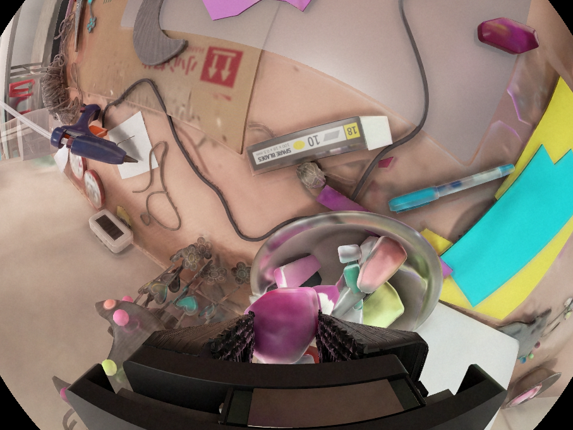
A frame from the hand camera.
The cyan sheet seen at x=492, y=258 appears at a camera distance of 16.7cm.
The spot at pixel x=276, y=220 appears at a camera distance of 22.8cm.
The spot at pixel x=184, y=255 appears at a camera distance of 22.4cm.
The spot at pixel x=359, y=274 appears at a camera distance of 17.6cm.
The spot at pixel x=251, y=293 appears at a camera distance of 29.0cm.
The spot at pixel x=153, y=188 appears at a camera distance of 26.4cm.
